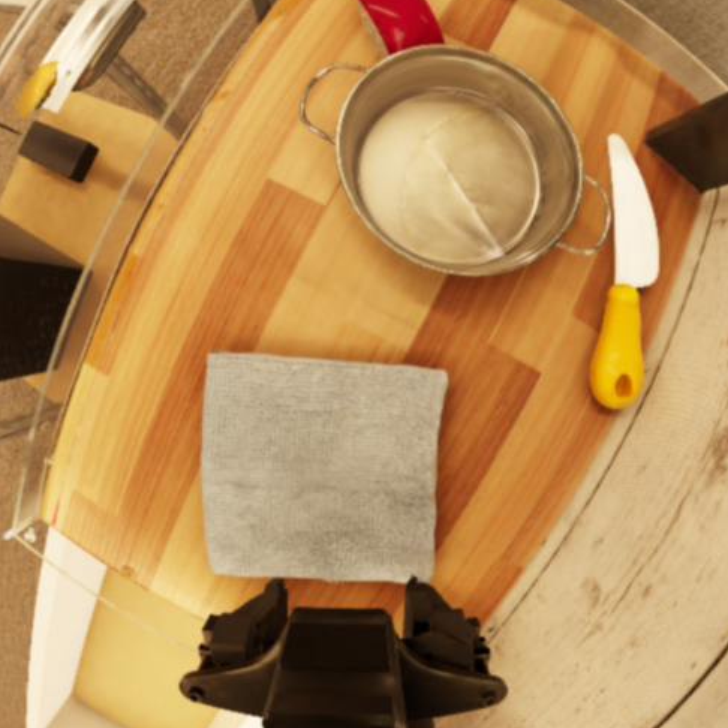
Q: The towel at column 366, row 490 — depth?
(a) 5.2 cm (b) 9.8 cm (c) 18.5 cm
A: (c)
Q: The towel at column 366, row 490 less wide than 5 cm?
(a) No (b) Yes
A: (a)
